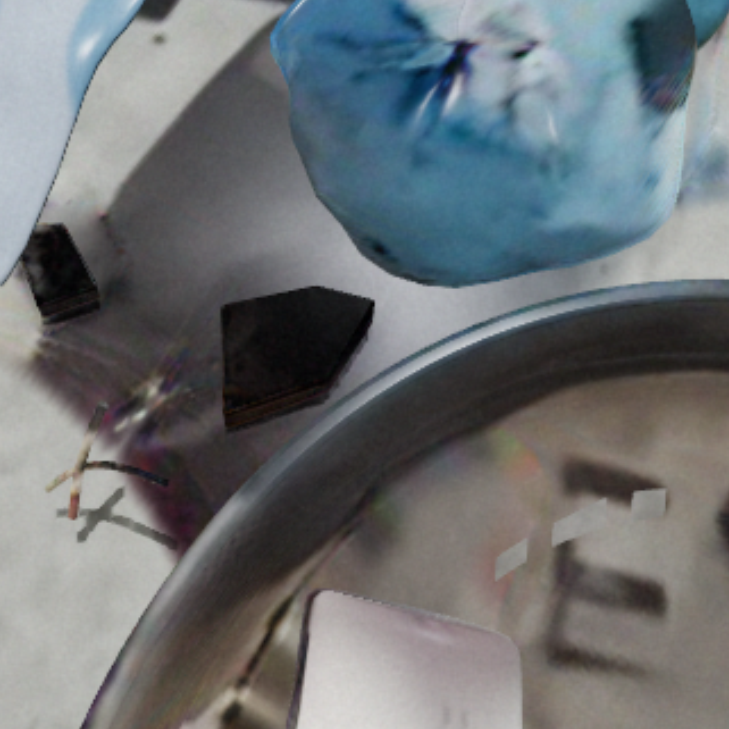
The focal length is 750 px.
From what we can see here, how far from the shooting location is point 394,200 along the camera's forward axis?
0.145 meters

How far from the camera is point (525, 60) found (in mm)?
146

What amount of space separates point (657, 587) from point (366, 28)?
0.395 feet

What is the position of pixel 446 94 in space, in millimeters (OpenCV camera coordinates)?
(16, -53, 142)

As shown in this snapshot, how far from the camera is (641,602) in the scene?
0.154m

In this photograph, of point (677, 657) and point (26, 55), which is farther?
point (677, 657)

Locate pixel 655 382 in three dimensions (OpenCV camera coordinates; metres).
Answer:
(0.062, 0.003, 0.164)

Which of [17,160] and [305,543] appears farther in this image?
[305,543]

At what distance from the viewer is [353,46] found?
0.434 ft

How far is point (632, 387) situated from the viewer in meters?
0.164

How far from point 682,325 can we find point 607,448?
30 mm

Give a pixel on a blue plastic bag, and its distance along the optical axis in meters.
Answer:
(468, 132), 0.143 meters

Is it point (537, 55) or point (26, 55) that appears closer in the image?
point (26, 55)

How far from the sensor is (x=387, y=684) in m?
0.100

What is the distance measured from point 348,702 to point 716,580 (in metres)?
0.089

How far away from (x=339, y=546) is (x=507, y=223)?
0.237 feet

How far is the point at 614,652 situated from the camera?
15.2 centimetres

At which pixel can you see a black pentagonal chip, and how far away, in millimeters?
(264, 375), 162 millimeters

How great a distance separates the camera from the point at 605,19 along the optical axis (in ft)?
0.492
